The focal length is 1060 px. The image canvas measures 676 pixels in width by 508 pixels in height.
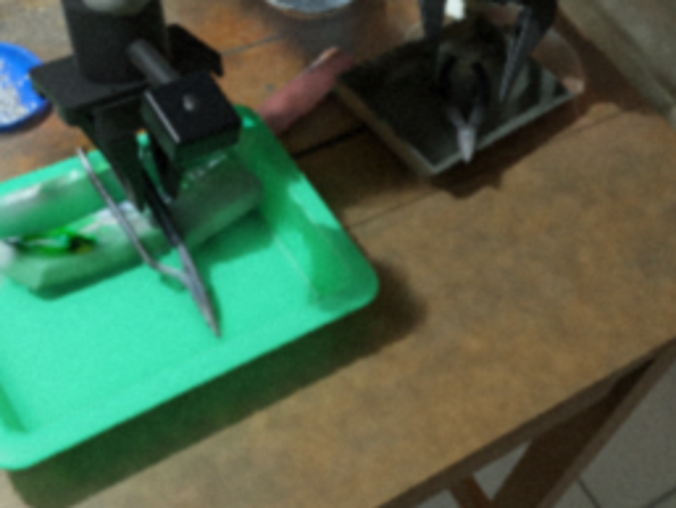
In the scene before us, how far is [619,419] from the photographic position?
1024 mm

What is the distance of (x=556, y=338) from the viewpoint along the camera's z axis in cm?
74.1

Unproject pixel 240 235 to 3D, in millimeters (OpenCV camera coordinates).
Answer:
(-67, -13, 750)

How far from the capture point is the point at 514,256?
77.7cm

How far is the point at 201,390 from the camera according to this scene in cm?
68.1

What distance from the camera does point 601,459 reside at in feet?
5.366

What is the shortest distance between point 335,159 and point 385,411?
0.212 m

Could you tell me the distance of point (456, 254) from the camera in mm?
771

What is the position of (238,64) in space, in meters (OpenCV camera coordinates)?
(-0.077, -0.149, 0.846)

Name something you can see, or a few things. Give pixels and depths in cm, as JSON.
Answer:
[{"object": "long nose pliers", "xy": [156, 209], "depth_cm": 71.1}, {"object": "green tray", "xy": [48, 340], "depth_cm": 68.3}]

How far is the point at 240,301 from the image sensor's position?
719 mm

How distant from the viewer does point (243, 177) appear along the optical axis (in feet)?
2.482
